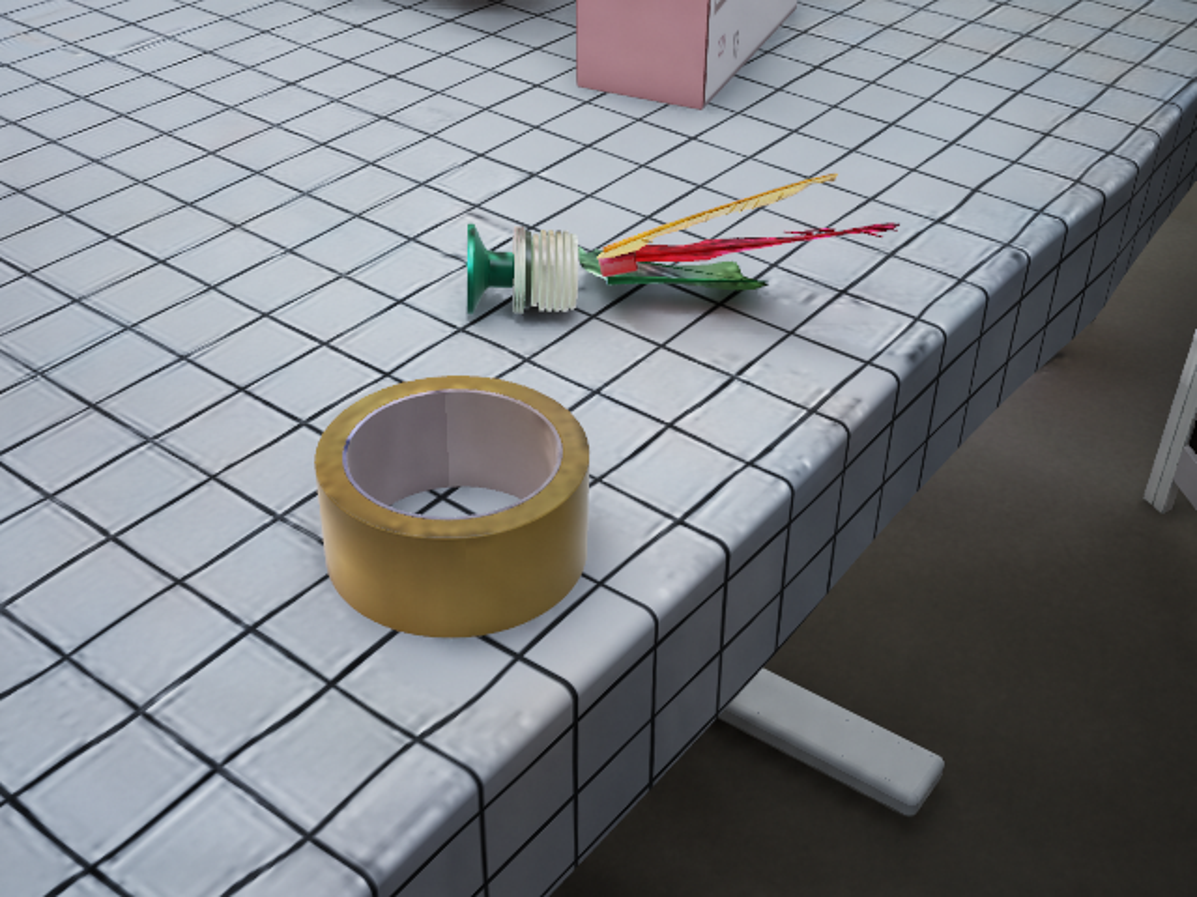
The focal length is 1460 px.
The yellow tape roll at pixel [461, 445] width (m)?
0.092
Looking at this photo, what's the depth of the yellow tape roll at pixel [461, 445] (m)?
0.557
